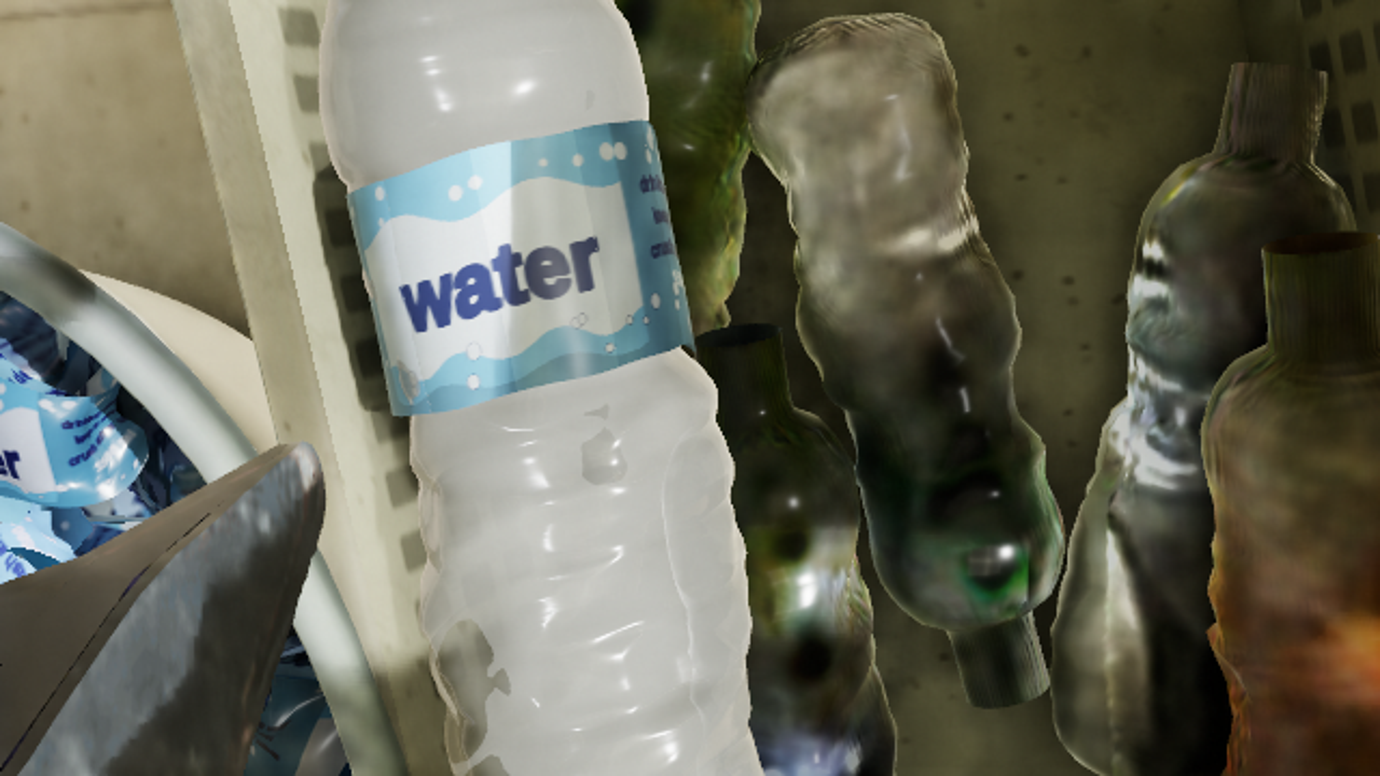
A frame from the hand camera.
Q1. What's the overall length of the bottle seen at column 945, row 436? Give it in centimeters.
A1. 21.7

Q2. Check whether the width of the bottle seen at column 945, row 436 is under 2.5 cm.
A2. Nope.

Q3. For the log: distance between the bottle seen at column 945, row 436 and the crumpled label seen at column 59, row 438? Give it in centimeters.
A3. 26.1

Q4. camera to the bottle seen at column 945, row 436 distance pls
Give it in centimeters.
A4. 42.3

